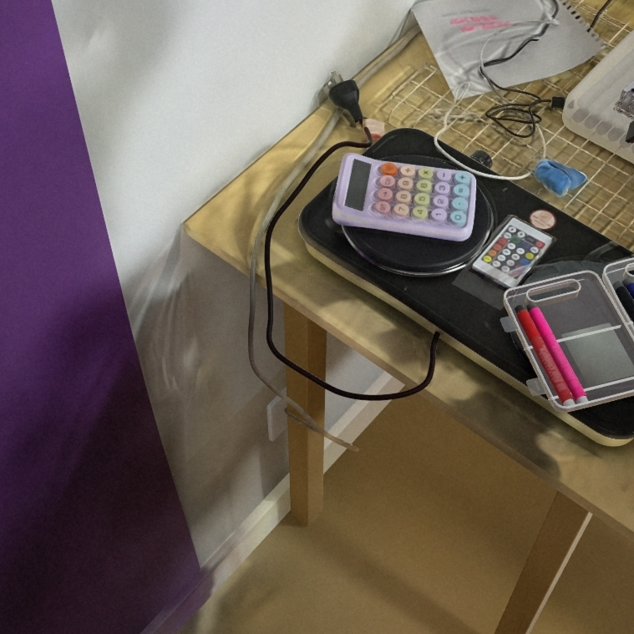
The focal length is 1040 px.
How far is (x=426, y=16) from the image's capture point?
133.1cm

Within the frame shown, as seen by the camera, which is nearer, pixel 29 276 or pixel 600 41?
pixel 29 276

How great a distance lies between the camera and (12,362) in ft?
3.459

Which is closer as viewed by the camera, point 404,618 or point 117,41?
point 117,41

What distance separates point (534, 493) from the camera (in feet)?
6.736

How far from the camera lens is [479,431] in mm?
1028

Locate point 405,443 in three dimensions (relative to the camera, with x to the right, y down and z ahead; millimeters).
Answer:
(181, 259, 2115)

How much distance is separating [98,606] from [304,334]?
0.532 metres

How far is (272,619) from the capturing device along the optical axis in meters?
1.904

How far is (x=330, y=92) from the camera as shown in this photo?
4.096ft

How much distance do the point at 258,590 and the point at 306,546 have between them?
0.408ft

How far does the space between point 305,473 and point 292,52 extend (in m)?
0.874

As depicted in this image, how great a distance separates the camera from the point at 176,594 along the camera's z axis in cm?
182.2

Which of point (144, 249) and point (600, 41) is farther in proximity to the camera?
point (600, 41)

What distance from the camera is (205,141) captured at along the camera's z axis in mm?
1122

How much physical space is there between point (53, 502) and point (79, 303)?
0.319 m

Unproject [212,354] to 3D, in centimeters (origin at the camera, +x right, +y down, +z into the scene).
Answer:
(-14.3, 5.2, 142.3)
